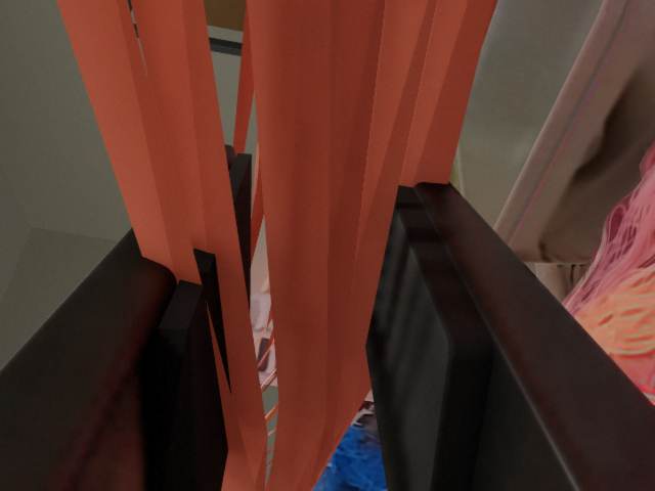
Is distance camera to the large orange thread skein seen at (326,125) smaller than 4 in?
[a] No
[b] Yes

b

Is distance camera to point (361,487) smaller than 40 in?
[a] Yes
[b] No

a

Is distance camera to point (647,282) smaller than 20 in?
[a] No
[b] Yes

b

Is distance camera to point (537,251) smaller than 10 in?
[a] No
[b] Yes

a

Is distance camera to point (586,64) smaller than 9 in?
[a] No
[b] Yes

a

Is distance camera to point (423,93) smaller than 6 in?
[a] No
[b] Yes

b

